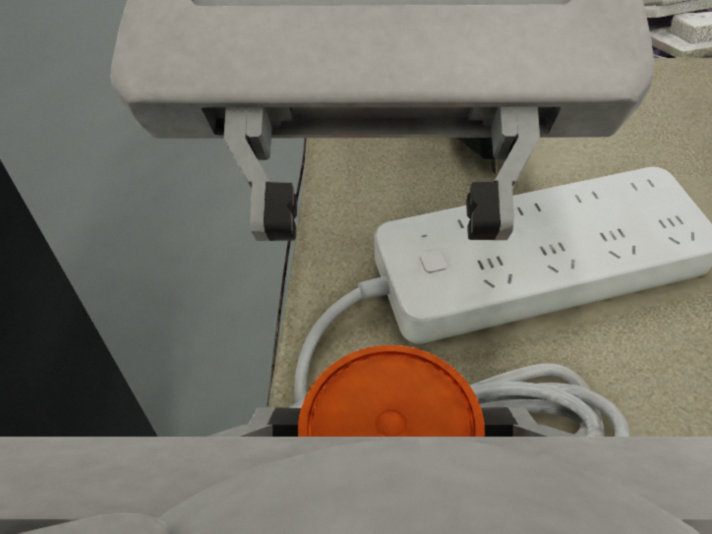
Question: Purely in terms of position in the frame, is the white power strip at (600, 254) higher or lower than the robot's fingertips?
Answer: higher

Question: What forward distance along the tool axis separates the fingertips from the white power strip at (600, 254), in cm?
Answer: 24.4

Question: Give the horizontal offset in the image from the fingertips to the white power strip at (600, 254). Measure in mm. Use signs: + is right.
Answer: +138

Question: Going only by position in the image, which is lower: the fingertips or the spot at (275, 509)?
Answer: the spot at (275, 509)

